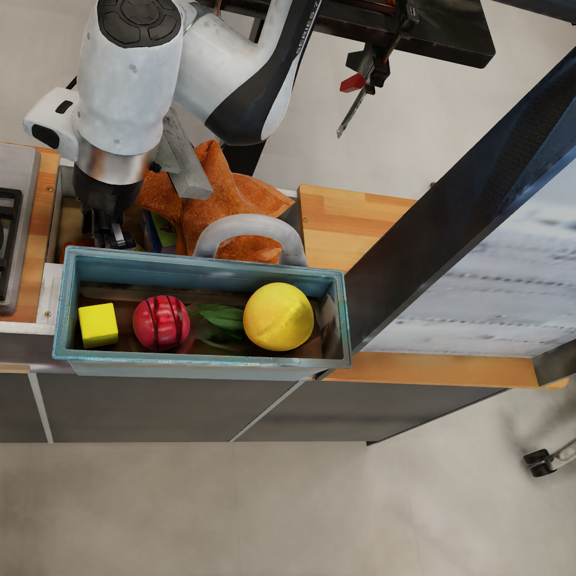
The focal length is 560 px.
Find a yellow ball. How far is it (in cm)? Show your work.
Pixel: (289, 325)
Endpoints: (243, 316), (313, 316)
Span in the image = 313 - 243 = 70 px
Actual span ~ 6.5 cm
Depth = focal length * actual span / span in the image = 560 * 6.5 / 70 = 52.0 cm
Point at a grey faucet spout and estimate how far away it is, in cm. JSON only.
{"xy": [282, 233], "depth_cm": 50.6}
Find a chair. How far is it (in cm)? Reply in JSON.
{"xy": [559, 460], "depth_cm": 131.2}
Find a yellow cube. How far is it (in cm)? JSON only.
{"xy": [101, 319], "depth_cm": 48.1}
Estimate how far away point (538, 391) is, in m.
1.511
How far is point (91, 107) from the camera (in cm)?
50.5
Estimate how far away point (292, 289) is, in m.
0.515
